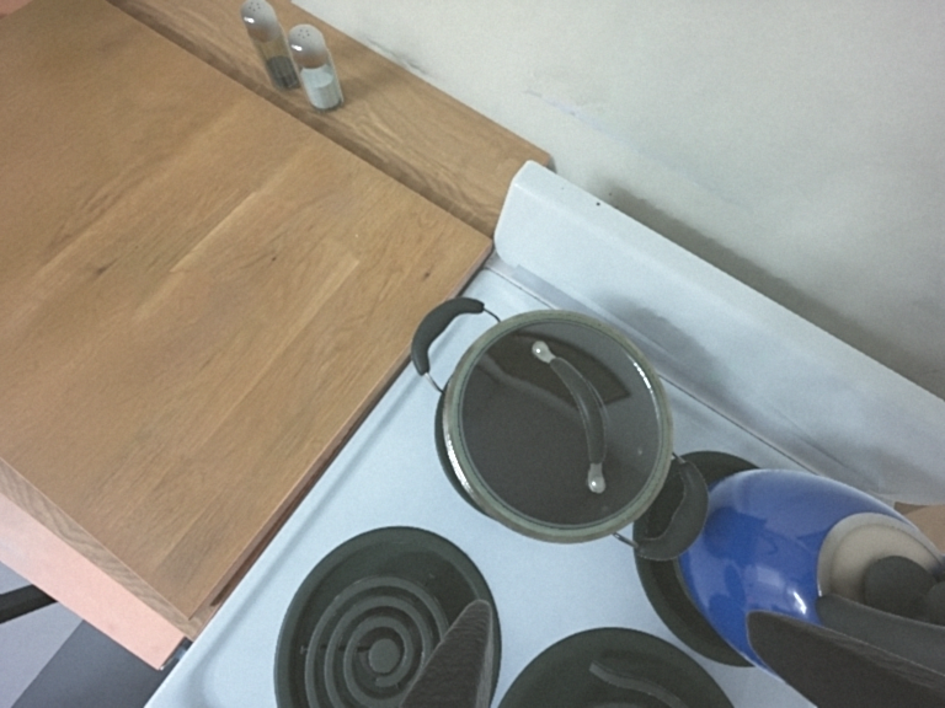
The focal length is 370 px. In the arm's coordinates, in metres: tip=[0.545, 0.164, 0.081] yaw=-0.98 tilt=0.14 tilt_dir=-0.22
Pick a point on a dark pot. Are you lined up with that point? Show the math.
Dark pot: pixel (677, 534)
Going straight down, the gripper lands at: (523, 533)
Offset right in the picture ≈ 0.118 m
Offset up in the picture ≈ -0.006 m
Picture right, in the arm's axes = (cos(yaw), sin(yaw)) = (cos(-0.98), sin(-0.98)) = (0.557, -0.830)
Picture up, in the arm's axes = (-sin(yaw), cos(yaw)) = (0.830, 0.557)
Move = offset right * picture right + offset up * picture up = 0.118 * (0.557, -0.830) + (-0.006) * (0.830, 0.557) = (0.061, -0.101) m
Target = tip + move = (0.545, 0.164) + (0.061, -0.101) = (0.606, 0.063) m
Length of the move = sqrt(0.061^2 + (-0.101)^2) = 0.118 m
Lined up (within 0.02 m)? 0.118 >= 0.02, so no
